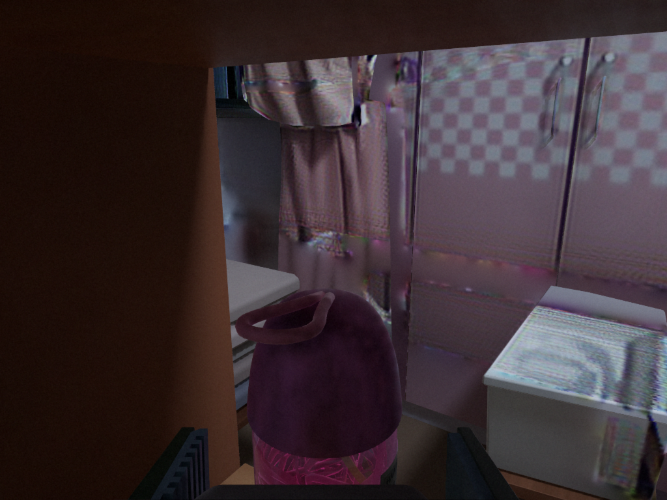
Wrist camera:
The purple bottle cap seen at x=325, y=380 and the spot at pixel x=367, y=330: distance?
Roughly 0.014 m

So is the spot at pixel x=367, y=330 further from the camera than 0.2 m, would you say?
No

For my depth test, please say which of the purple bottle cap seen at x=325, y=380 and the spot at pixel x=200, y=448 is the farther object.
The spot at pixel x=200, y=448

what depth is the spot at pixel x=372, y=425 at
Roughly 0.099 m

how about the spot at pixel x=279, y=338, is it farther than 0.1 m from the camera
No

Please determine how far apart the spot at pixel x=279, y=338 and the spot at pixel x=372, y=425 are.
Roughly 0.036 m

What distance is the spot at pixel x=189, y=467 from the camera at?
Roughly 0.112 m

